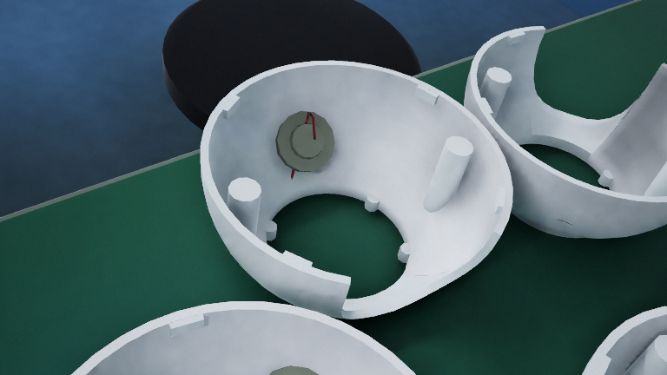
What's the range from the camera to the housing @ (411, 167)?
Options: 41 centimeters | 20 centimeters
20 centimeters

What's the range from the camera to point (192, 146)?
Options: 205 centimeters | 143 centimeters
143 centimeters

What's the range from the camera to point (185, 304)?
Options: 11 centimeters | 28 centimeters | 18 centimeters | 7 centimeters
18 centimeters

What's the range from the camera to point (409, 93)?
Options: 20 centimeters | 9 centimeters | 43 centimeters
20 centimeters

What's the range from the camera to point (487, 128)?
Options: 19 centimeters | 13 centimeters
19 centimeters

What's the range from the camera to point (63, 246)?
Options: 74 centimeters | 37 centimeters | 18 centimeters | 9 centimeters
18 centimeters

